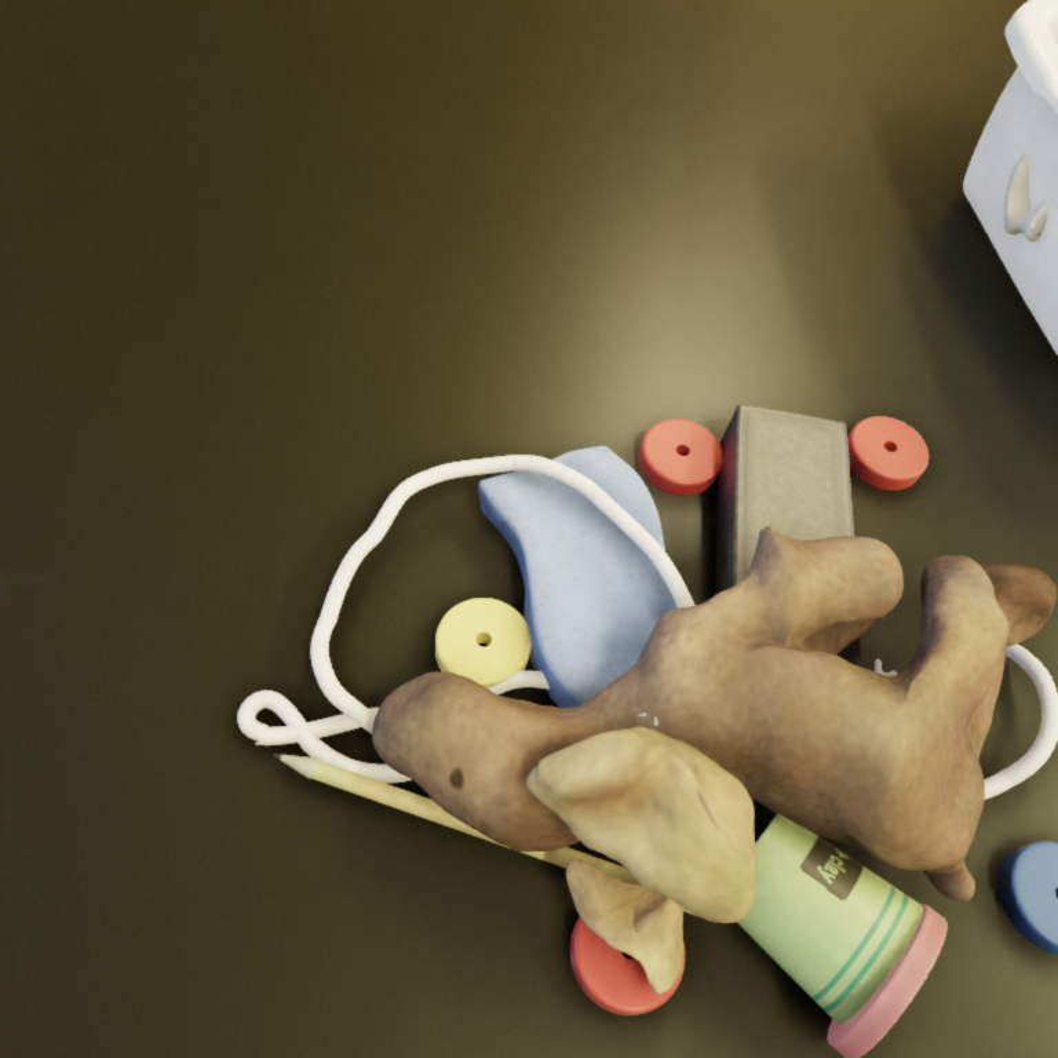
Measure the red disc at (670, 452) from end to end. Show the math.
Actual size ≈ 3.6 cm
Endpoints: (643, 439), (716, 475)
Apparent size = sqrt((716 - 643)^2 + (475 - 439)^2) = 81 px
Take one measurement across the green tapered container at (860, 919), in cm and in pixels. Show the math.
Actual size ≈ 4.1 cm
Endpoints: (782, 968), (854, 860)
Apparent size = sqrt((854 - 782)^2 + (968 - 860)^2) = 130 px
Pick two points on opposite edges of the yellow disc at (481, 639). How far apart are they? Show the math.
Actual size ≈ 3.6 cm
Endpoints: (439, 625), (528, 656)
Apparent size = sqrt((528 - 439)^2 + (656 - 625)^2) = 94 px
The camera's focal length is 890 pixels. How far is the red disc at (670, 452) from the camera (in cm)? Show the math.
Depth = focal length * actual size / apparent size = 890 * 3.6 / 81 = 39.6 cm
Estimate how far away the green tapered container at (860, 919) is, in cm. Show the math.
Depth = focal length * actual size / apparent size = 890 * 4.1 / 130 = 28.1 cm
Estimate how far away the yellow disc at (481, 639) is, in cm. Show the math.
Depth = focal length * actual size / apparent size = 890 * 3.6 / 94 = 34.1 cm
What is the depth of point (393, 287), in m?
0.452
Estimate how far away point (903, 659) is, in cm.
36.9
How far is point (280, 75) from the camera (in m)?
0.535
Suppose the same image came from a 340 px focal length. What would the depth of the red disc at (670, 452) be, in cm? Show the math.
Depth = focal length * actual size / apparent size = 340 * 3.6 / 81 = 15.1 cm
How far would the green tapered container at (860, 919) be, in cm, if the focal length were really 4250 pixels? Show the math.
Depth = focal length * actual size / apparent size = 4250 * 4.1 / 130 = 134.0 cm
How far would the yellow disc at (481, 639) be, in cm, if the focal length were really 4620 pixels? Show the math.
Depth = focal length * actual size / apparent size = 4620 * 3.6 / 94 = 176.9 cm
